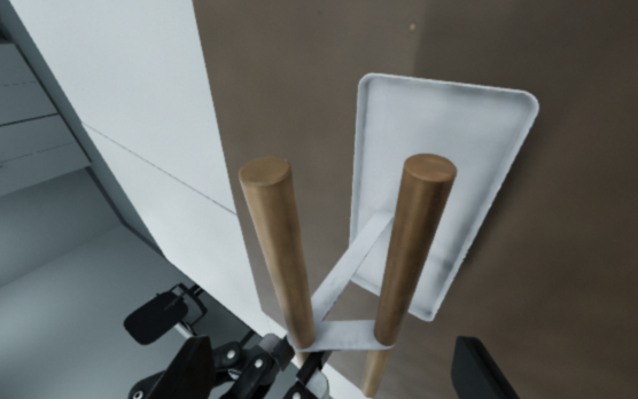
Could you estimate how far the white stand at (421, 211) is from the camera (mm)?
71mm

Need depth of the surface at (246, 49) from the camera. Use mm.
300mm

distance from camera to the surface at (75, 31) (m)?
0.549m

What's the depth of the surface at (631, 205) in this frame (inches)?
6.4in

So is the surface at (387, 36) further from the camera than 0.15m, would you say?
yep

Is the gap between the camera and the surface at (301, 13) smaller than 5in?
nope

